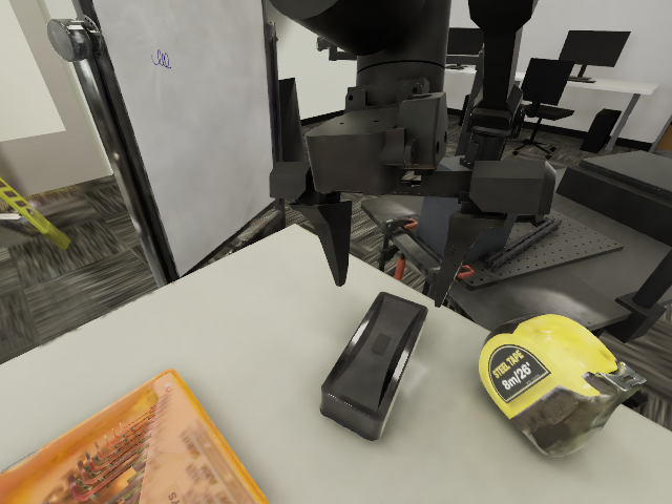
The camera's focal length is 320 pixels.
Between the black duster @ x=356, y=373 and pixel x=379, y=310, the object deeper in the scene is pixel x=379, y=310.
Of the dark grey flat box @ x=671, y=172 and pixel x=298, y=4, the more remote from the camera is the dark grey flat box @ x=671, y=172.
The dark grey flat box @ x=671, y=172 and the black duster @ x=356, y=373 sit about 120.4 centimeters from each other.
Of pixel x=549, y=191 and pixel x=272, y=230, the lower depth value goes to pixel x=549, y=191.
